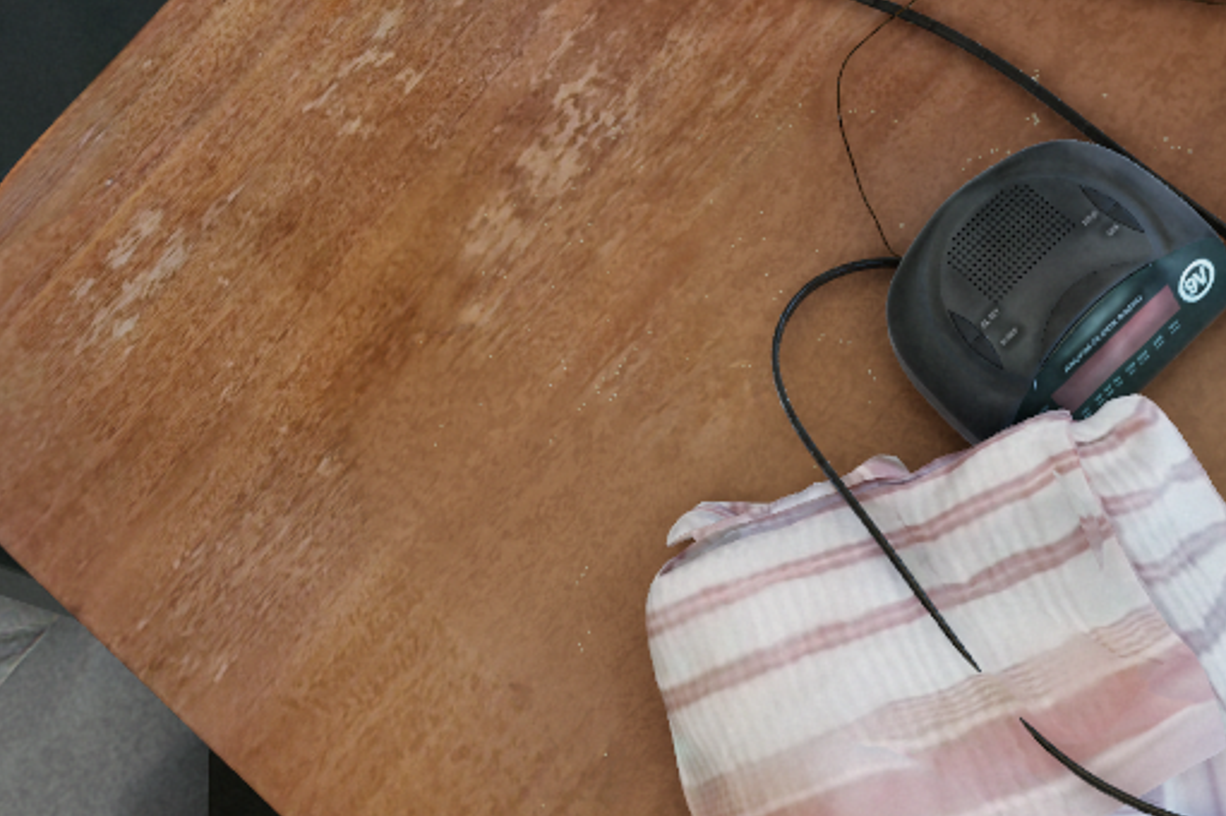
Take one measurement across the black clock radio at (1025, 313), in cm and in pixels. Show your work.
Real size ≈ 13.2 cm
Edge pixels: (933, 406), (1158, 181)
Size in pixels = √((1158 - 933)² + (406 - 181)²) = 318 px
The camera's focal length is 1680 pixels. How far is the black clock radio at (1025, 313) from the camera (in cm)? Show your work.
Distance from the camera = focal length · real size / size in pixels = 1680 · 13.2 / 318 = 69.7 cm
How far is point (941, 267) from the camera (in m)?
0.693
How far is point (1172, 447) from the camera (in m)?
0.651
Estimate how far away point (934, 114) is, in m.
0.770
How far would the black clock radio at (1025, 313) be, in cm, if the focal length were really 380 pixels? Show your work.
Distance from the camera = focal length · real size / size in pixels = 380 · 13.2 / 318 = 15.8 cm
